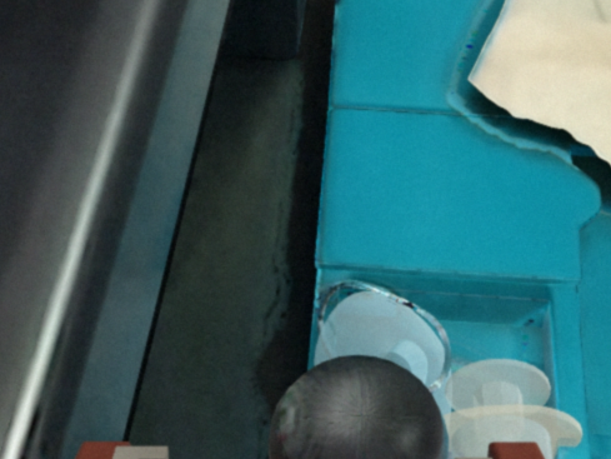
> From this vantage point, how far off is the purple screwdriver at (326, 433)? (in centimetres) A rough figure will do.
7 centimetres.
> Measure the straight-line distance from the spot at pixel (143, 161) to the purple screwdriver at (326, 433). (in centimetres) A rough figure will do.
6 centimetres.
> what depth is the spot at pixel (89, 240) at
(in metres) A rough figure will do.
0.11 metres.
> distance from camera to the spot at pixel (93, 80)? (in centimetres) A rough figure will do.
12 centimetres.
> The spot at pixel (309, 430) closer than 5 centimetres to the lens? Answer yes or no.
No.
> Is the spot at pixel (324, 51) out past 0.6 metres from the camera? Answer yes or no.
No.
